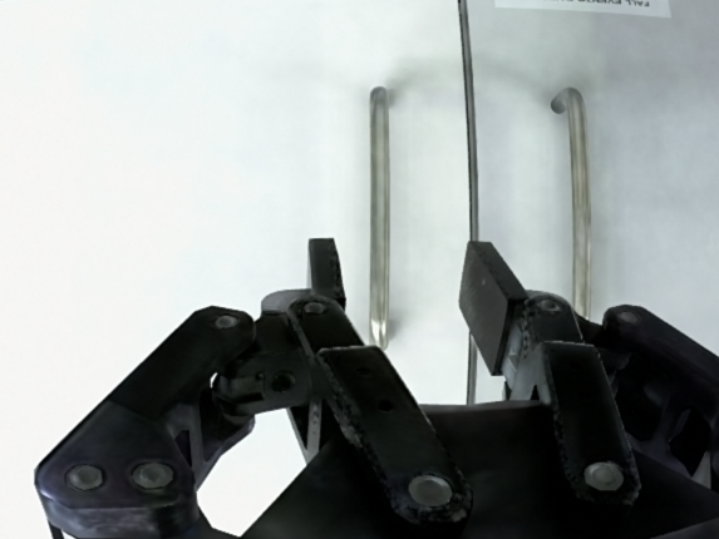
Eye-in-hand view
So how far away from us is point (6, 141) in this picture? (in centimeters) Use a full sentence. The picture puts point (6, 141) at a depth of 26.6 centimeters.
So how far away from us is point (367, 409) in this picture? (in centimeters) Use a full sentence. The picture puts point (367, 409) at a depth of 9.0 centimeters.
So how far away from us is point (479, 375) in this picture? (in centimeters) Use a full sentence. The picture puts point (479, 375) at a depth of 25.9 centimeters.
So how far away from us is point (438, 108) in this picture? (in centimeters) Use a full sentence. The picture puts point (438, 108) at a depth of 25.9 centimeters.
